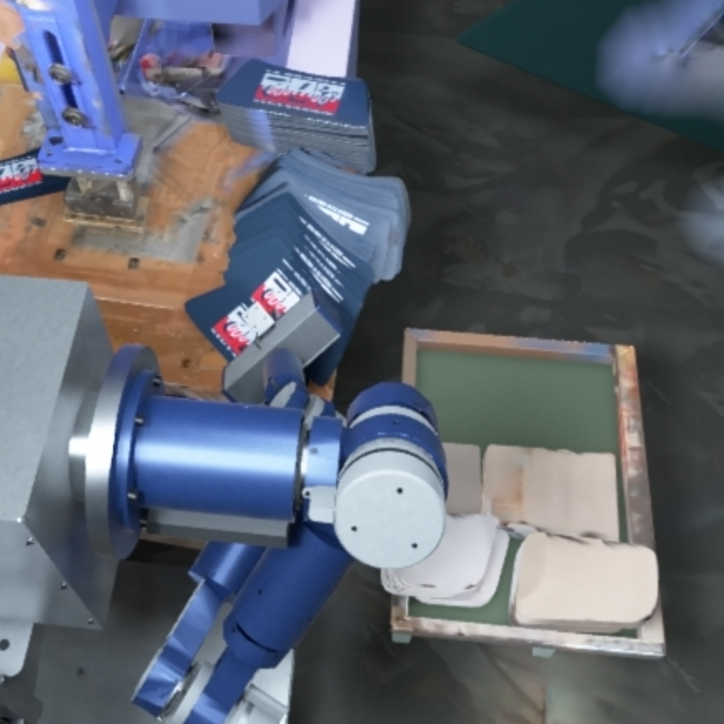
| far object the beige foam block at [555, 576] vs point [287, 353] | the beige foam block at [555, 576] |
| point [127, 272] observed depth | 1.33 m |
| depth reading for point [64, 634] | 1.65 m |
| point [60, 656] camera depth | 1.63 m |
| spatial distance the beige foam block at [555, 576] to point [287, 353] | 0.59 m |
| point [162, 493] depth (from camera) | 0.68 m |
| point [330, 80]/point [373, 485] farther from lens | point [330, 80] |
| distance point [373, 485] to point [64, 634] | 1.20 m |
